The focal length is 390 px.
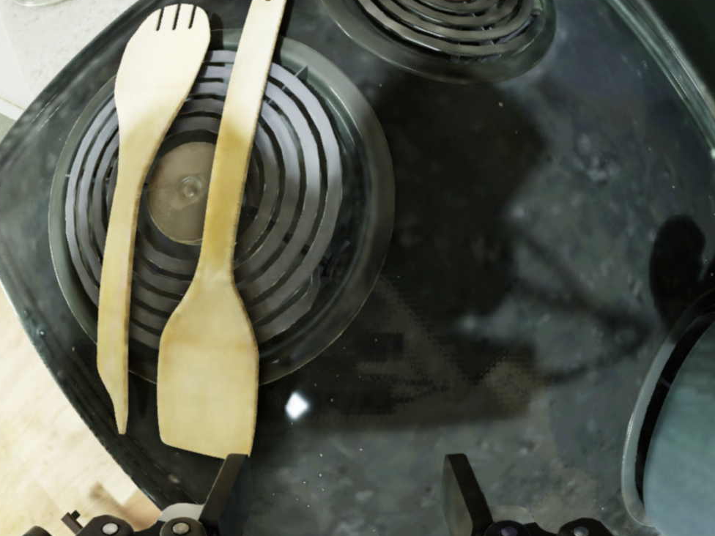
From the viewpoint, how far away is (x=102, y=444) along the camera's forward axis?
20.9cm

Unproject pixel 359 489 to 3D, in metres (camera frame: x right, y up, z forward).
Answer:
(0.002, -0.145, 0.226)

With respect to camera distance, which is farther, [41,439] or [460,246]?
[41,439]

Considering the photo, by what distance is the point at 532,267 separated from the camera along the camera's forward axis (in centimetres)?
23.2

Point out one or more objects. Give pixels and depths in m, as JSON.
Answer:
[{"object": "light wooden utensil", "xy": [162, 53], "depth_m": 0.203}, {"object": "wooden spatula", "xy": [217, 392], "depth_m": 0.201}]

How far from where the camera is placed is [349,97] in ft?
0.732

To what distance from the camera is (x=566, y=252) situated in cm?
23.3

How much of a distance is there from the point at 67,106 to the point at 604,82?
41.5cm

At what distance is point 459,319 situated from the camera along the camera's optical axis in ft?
0.752

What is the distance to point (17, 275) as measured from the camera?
20.9cm

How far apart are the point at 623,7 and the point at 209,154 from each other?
14.34 inches

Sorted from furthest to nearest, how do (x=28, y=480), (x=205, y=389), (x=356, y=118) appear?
(x=28, y=480) → (x=356, y=118) → (x=205, y=389)

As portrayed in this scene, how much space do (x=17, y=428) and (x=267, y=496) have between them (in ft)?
5.506

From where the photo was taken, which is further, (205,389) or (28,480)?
(28,480)

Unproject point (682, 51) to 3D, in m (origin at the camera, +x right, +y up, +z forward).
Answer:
(0.294, 0.196, 0.223)

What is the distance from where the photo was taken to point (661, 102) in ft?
0.789

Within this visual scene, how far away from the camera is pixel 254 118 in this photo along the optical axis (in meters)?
0.203

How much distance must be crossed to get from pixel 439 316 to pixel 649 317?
0.176 metres
